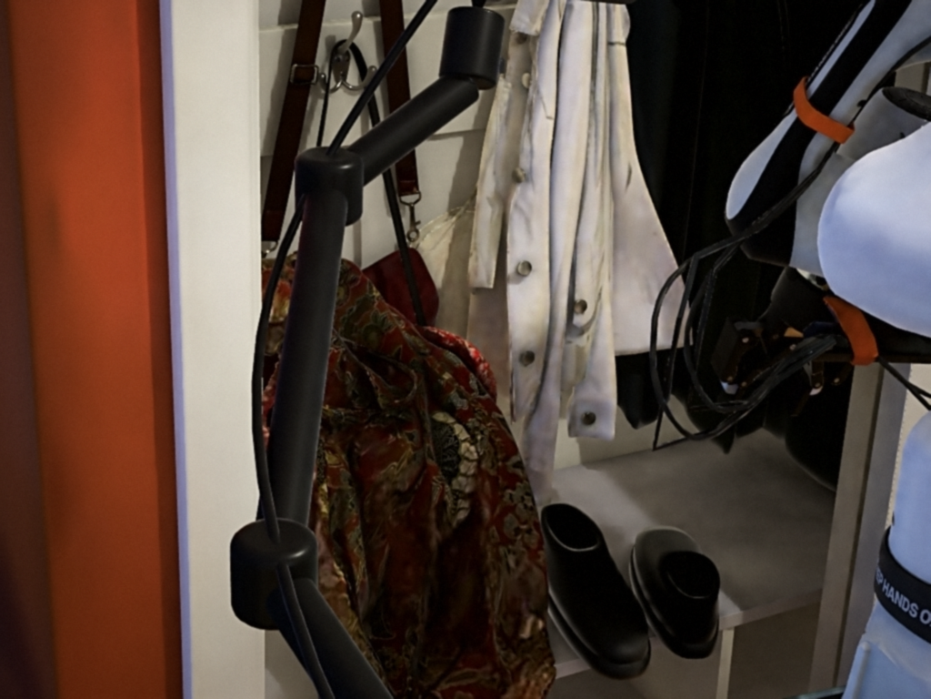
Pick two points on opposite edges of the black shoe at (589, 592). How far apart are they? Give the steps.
Real span ≈ 9.3 cm
Edge pixels: (549, 614), (621, 575)
Span in pixels = √((621 - 549)² + (614 - 575)²) = 82 px
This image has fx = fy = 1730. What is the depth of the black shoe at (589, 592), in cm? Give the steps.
Distance = focal length × real span / span in pixels = 1730 × 9.3 / 82 = 196.2 cm
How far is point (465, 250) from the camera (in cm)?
203.4
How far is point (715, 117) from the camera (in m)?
2.003
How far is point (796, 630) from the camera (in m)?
2.322
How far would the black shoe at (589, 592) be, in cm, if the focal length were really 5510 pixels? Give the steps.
Distance = focal length × real span / span in pixels = 5510 × 9.3 / 82 = 624.9 cm
